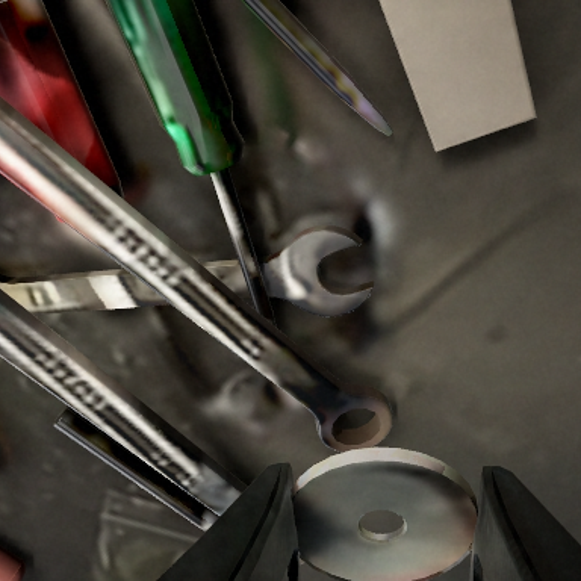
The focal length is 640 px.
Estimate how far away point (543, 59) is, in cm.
15.8
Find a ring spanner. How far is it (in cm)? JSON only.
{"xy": [200, 301], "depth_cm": 16.5}
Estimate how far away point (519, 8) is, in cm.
15.3
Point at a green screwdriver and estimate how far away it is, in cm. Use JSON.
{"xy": [159, 50], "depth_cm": 14.2}
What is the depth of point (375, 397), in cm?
19.8
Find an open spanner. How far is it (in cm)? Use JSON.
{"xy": [283, 274], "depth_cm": 18.2}
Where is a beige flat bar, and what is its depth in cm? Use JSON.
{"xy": [465, 103], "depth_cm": 15.5}
